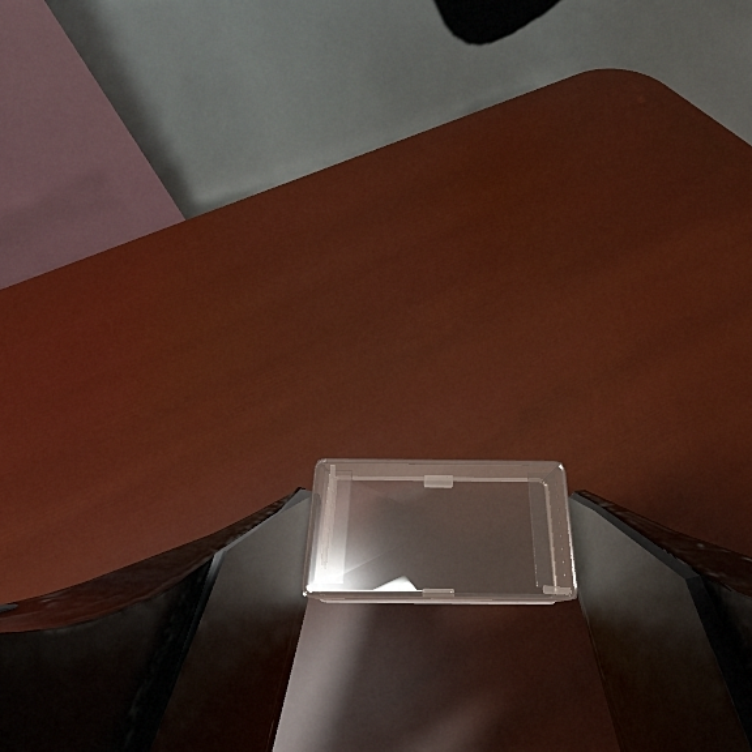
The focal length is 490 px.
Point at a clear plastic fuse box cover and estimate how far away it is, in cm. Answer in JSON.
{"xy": [366, 515], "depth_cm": 11.5}
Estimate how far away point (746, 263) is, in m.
0.219
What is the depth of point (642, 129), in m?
0.266
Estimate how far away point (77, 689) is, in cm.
4.6
